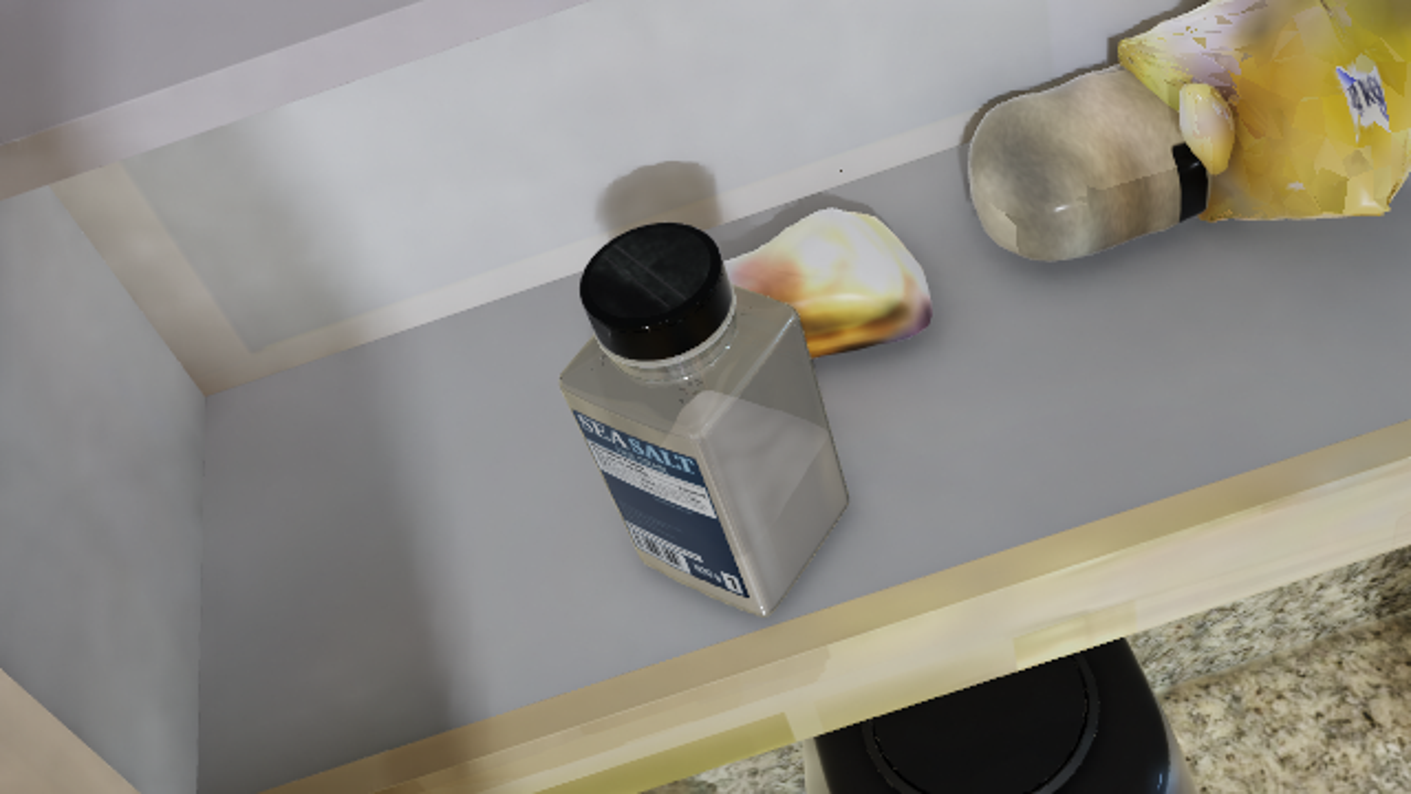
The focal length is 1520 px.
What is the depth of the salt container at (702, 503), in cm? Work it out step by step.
True size ≈ 9.6 cm
Edges: (613, 500), (828, 420)
Size in pixels = √((828 - 613)² + (500 - 420)²) = 229 px
Depth = focal length × true size / size in pixels = 1520 × 9.6 / 229 = 63.7 cm
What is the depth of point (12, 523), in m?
0.582
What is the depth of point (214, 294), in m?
0.784
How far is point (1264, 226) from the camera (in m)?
0.729
